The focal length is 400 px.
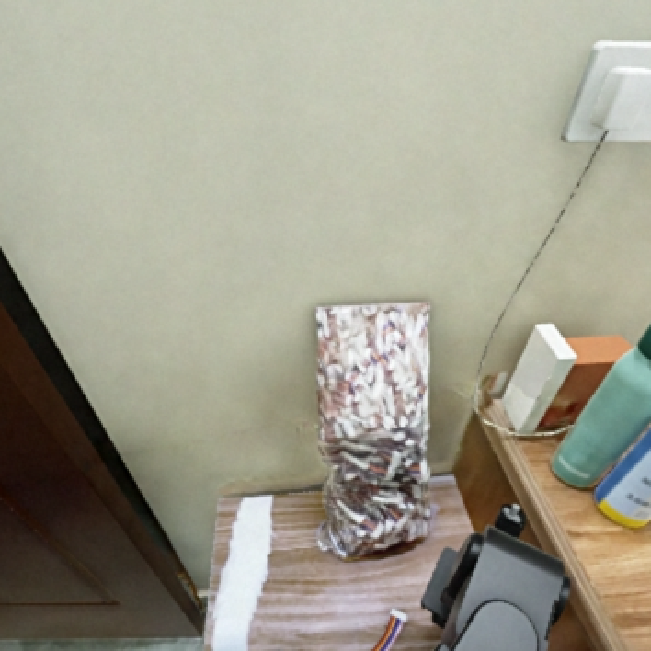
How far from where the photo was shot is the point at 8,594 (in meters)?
0.733

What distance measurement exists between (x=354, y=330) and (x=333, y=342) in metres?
0.029

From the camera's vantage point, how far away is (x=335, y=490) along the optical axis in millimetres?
500

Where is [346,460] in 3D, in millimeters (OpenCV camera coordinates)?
(29, 185, 483)

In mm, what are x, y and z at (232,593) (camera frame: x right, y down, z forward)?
(-129, 387, 495)

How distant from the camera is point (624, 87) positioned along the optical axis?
1.244 feet

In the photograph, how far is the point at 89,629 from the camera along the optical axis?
86.9 centimetres

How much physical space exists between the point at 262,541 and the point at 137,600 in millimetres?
448

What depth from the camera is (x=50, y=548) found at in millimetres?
616

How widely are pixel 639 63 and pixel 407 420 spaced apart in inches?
14.90

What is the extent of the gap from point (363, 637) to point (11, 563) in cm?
64.5

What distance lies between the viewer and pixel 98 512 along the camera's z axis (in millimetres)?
550

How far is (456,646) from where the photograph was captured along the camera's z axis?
0.697 ft

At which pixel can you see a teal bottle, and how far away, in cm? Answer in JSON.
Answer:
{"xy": [618, 412], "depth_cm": 37.9}

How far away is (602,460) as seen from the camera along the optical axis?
408 millimetres

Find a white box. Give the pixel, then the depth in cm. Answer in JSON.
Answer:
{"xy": [534, 388], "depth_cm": 48.0}
